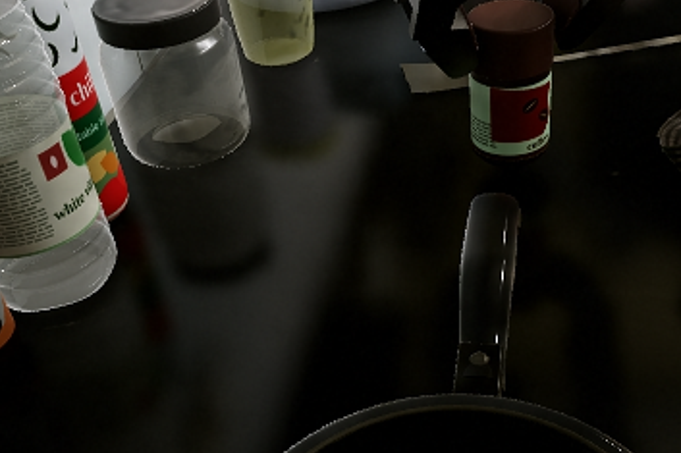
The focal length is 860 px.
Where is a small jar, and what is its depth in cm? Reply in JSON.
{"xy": [516, 105], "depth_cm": 54.3}
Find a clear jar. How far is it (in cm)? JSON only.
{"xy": [195, 114], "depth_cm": 61.1}
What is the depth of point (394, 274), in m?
0.52
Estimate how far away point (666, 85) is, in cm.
67.9
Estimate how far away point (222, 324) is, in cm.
49.4
